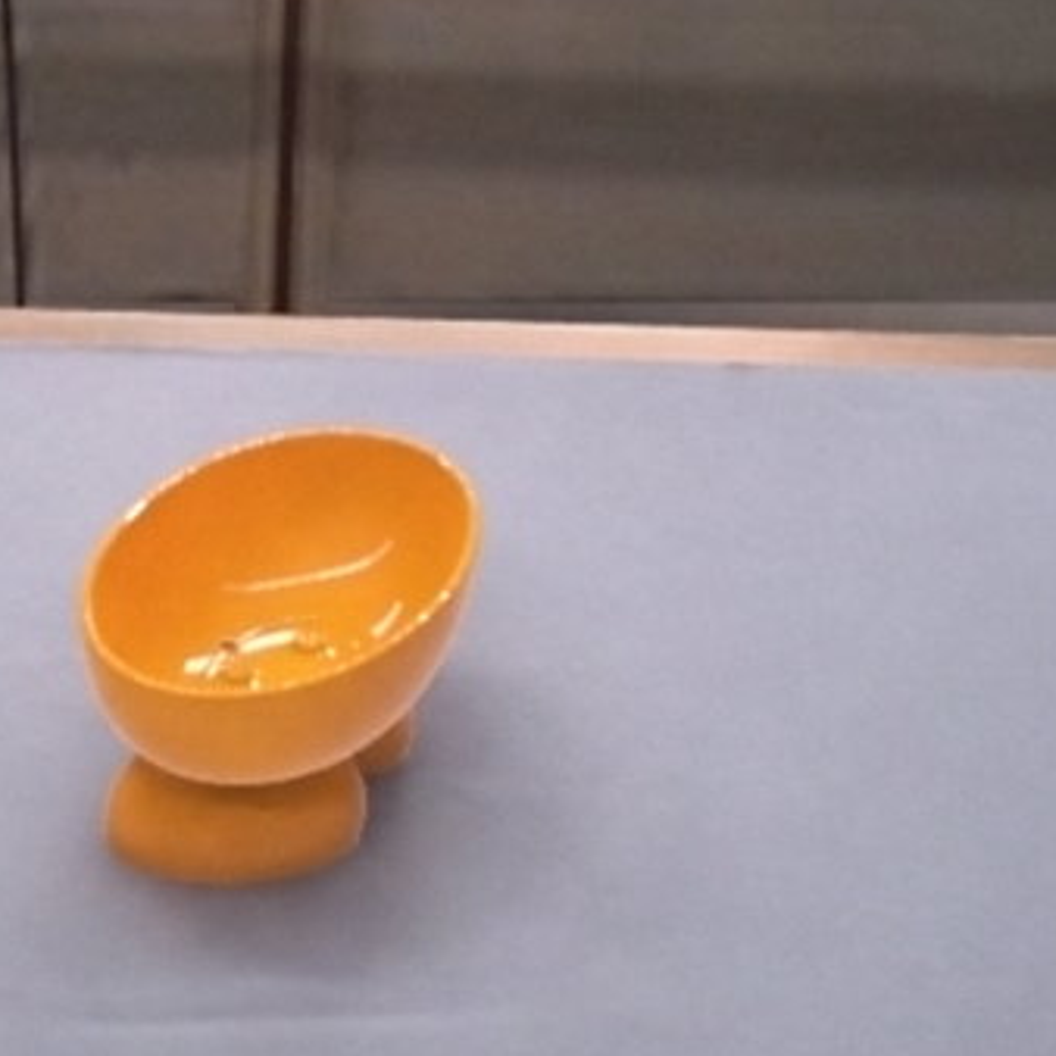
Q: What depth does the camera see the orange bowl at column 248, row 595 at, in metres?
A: I'd say 0.573 meters.
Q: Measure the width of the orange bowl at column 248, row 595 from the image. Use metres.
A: Roughly 0.075 meters.
